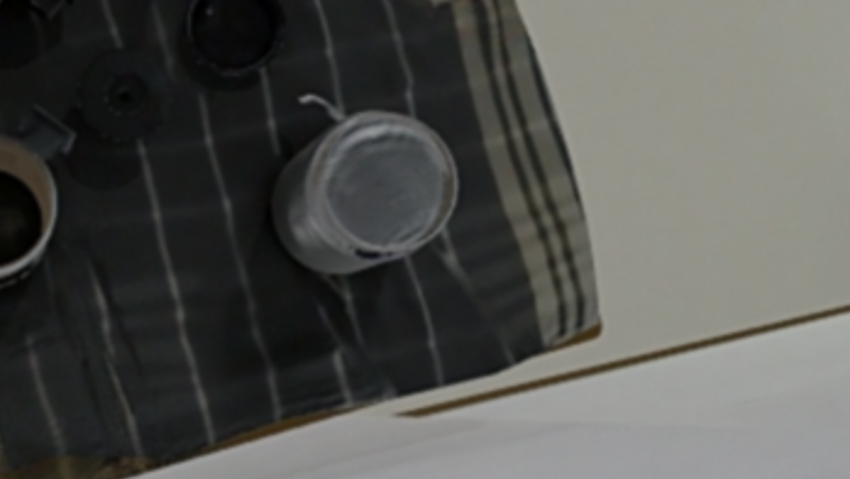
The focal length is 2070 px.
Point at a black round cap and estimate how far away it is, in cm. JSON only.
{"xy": [223, 8], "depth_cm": 122.8}
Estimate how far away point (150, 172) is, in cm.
120.7
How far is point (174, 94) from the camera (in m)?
1.217
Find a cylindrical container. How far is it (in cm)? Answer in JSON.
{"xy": [370, 191], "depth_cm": 107.8}
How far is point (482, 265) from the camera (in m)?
1.216
